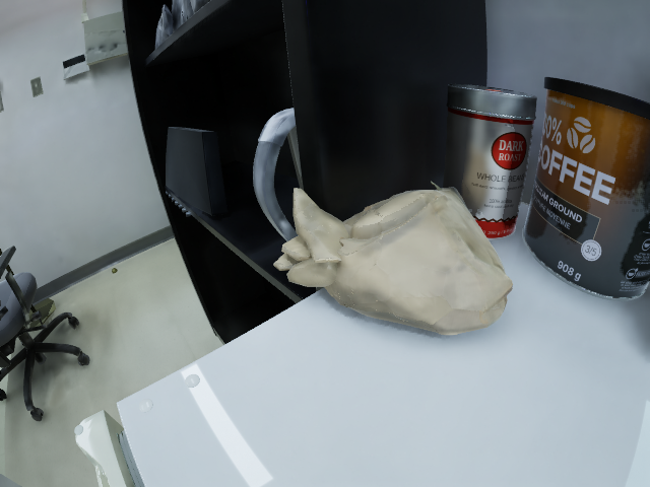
Along the camera's viewing axis, the office chair at (17, 296) is 0.722 meters out.
The spot at pixel (338, 60) lies at roughly 0.191 meters from the camera.
Looking at the spot at pixel (494, 116) and the spot at pixel (462, 12), the one further back is the spot at pixel (462, 12).
Seen from the camera, the spot at pixel (229, 216) lies at a depth of 0.652 meters.
